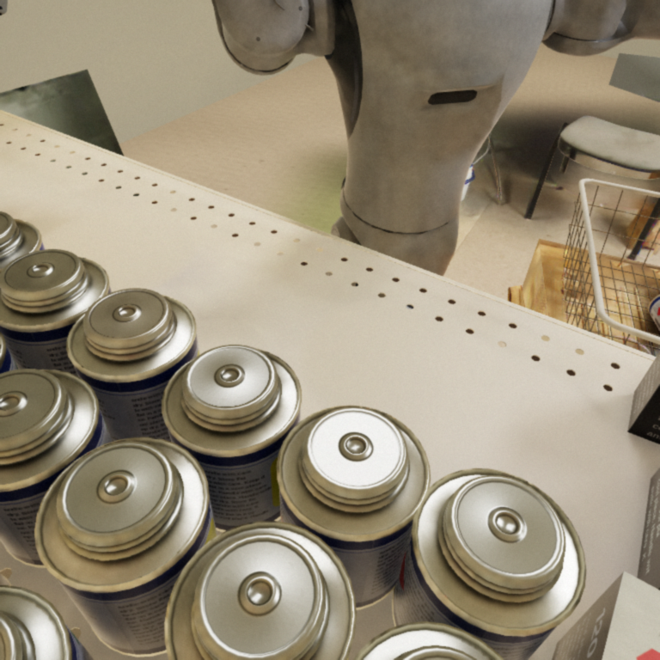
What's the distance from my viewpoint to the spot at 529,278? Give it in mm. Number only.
1311
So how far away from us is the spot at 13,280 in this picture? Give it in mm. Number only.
306
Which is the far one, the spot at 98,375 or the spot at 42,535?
spot at 98,375
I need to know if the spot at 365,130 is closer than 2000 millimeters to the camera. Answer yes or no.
Yes.
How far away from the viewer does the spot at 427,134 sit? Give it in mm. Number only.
814
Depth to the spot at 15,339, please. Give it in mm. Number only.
307
